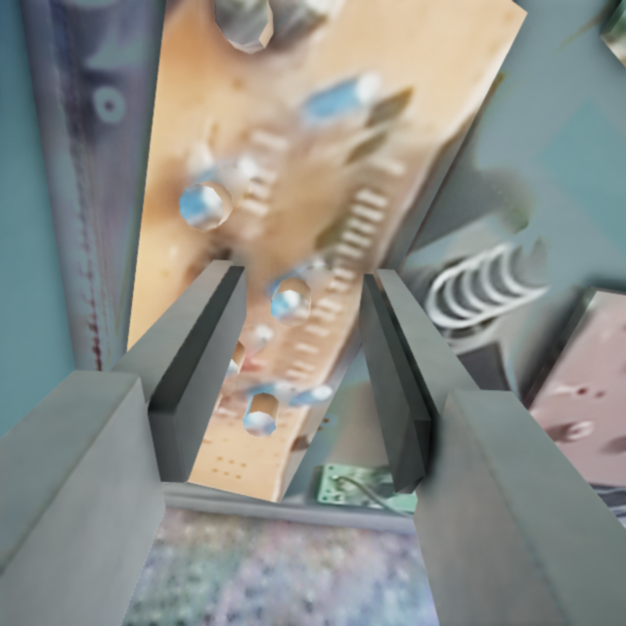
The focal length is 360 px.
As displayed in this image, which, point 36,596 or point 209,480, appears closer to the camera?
point 36,596

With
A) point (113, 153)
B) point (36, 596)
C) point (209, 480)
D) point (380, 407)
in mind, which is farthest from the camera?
point (209, 480)

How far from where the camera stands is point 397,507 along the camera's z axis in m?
0.130

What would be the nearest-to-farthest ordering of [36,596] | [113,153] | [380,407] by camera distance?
1. [36,596]
2. [380,407]
3. [113,153]

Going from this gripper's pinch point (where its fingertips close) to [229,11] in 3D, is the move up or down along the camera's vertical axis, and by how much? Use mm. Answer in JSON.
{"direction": "up", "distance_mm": 44}

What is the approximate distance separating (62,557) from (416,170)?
7.8 centimetres

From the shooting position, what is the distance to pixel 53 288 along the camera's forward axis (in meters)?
0.088

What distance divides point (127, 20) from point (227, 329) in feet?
0.195

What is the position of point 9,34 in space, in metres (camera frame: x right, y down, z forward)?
(-0.054, -0.050, 0.065)

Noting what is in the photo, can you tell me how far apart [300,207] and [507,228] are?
48 mm

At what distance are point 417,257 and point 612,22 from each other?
5.3 centimetres

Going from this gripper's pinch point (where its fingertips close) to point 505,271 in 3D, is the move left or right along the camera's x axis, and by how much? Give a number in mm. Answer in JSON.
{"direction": "right", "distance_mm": 49}

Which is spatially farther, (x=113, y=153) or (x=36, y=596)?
(x=113, y=153)

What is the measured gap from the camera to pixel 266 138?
0.236 feet

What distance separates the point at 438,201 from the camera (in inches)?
3.19

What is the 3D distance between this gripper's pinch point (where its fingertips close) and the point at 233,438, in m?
0.055

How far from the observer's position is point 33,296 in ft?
0.274

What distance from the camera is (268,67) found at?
0.067 metres

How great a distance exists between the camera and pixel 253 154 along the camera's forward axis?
7.3 cm

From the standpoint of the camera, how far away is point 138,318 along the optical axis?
0.091m

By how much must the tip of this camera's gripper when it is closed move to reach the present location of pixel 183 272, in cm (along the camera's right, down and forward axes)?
(-2.8, -0.5, 0.4)

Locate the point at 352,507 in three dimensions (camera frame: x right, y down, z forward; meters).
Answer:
(0.014, 0.069, 0.130)

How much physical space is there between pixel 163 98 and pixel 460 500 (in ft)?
0.262

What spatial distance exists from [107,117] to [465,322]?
9.4 cm

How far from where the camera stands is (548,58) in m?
0.069

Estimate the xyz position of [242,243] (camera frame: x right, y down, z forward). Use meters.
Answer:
(-0.016, -0.016, 0.082)
